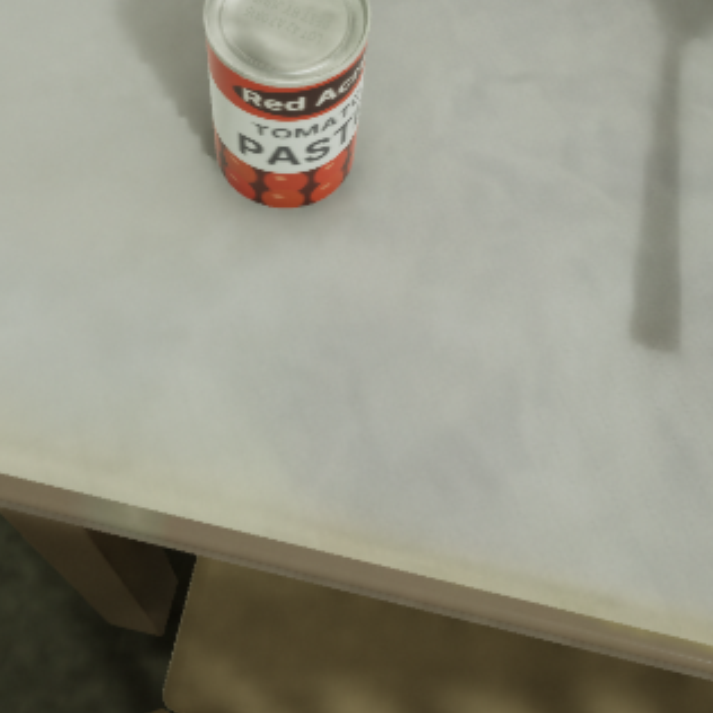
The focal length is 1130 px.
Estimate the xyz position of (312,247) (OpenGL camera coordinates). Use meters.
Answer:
(-0.016, 0.041, -0.418)

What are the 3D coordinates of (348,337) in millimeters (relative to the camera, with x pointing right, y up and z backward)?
(-3, 7, -406)

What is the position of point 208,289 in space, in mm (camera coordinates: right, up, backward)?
(-54, 24, -409)

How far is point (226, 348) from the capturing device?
0.40m

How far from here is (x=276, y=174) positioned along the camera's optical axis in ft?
1.30

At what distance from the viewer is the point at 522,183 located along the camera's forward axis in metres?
0.43

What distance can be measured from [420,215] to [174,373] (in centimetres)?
11.0

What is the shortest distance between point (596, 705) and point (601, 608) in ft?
1.00

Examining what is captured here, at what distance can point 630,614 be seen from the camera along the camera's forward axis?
1.247 ft

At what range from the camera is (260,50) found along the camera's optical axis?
0.35 m

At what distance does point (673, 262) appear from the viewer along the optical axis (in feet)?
1.39

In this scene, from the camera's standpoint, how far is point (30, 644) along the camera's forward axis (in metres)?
1.09

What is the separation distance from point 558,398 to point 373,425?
0.217 ft

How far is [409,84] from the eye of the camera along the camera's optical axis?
445mm

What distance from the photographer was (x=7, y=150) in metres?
0.42

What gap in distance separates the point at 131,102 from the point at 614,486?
9.07 inches
